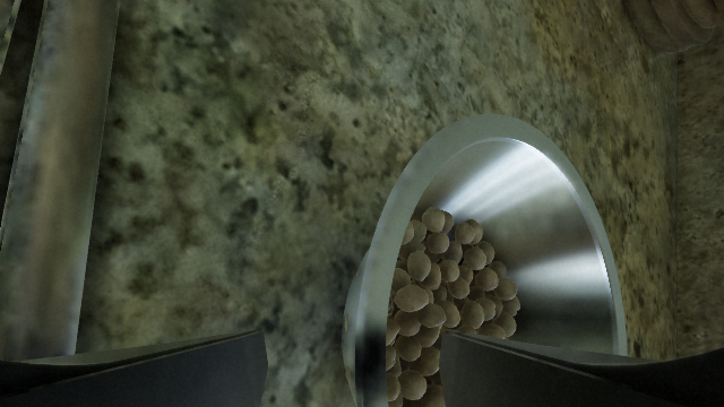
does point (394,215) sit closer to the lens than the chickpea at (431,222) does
yes
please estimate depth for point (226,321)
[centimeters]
The depth is 13.2 centimeters.
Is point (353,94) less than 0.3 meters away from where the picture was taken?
yes
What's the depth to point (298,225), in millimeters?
It's 151 millimeters away.
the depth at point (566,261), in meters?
Looks like 0.192 meters.
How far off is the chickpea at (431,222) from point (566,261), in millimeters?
~65 millimeters
